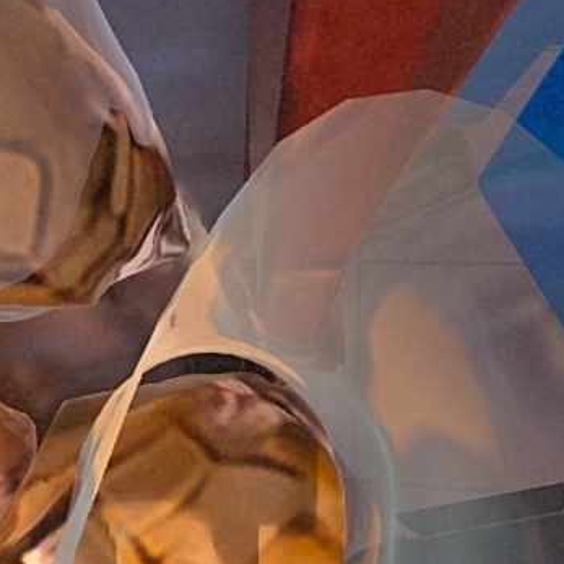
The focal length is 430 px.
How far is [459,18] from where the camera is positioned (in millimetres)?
81

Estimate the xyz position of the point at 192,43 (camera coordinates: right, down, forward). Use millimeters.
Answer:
(-62, -132, 283)

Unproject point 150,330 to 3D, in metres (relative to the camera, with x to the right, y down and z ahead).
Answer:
(-0.079, 0.030, 0.233)

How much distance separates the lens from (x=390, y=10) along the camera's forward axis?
0.254ft

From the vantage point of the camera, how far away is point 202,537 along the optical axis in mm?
117

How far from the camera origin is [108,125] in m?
0.13

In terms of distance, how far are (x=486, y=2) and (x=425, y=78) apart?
0.01 m

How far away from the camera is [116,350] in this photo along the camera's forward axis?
0.23m

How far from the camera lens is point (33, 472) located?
125 millimetres

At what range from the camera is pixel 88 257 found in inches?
5.55

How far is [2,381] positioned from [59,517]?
14.9cm

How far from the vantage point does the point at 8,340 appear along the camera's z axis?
22.0 cm

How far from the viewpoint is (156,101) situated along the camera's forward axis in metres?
0.27

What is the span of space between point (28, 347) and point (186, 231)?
0.12 meters

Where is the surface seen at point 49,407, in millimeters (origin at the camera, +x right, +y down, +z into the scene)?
(-136, 72, 213)
